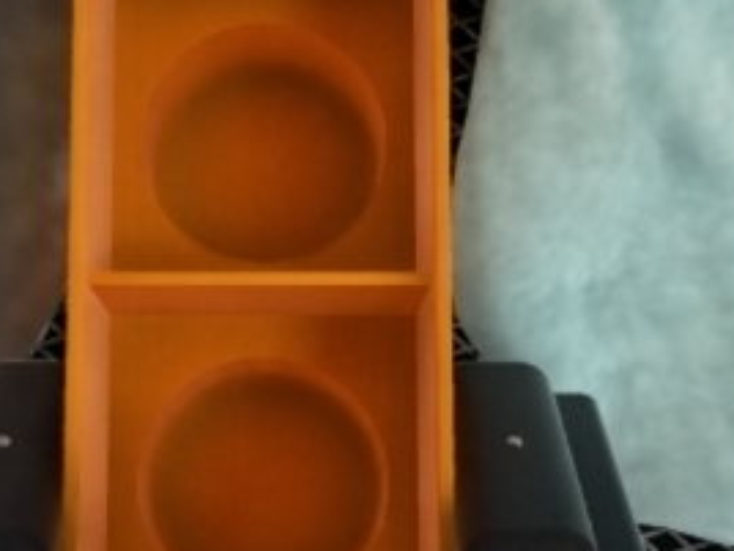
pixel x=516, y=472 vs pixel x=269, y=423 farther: pixel x=269, y=423
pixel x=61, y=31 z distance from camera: 20.4 centimeters
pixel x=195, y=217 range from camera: 19.5 centimeters
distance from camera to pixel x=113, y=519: 17.5 centimeters
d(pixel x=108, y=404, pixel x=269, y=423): 2.1 centimeters
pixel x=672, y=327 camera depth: 18.4 centimeters
